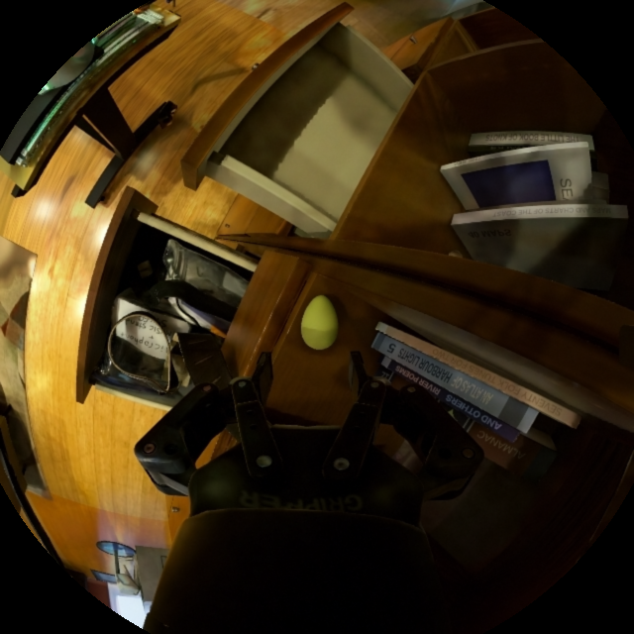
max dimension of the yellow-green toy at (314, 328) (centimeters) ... 5.2
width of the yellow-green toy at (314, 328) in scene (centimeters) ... 3.4
